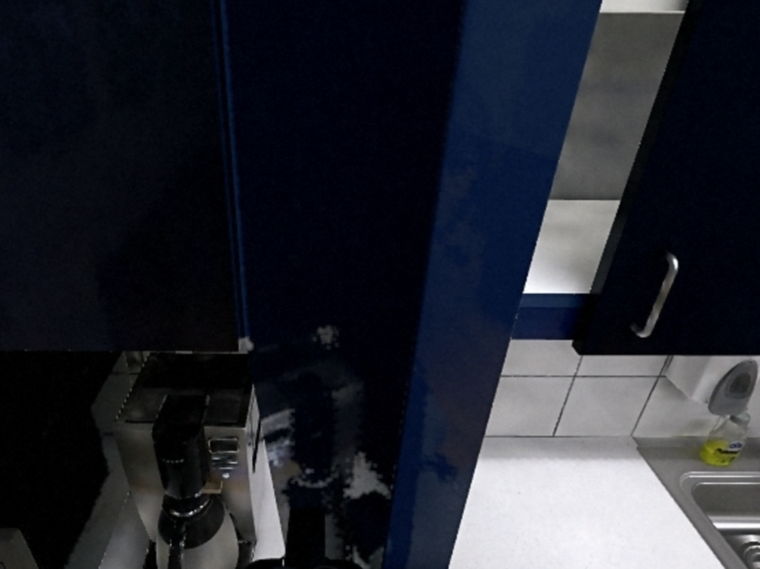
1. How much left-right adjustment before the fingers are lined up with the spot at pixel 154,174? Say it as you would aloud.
Left by sixteen centimetres
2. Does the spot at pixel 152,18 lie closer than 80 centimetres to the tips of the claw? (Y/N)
Y
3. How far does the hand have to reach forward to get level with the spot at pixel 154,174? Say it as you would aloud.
Thirty-one centimetres
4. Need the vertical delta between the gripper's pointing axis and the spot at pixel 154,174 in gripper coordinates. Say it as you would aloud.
Up by nineteen centimetres
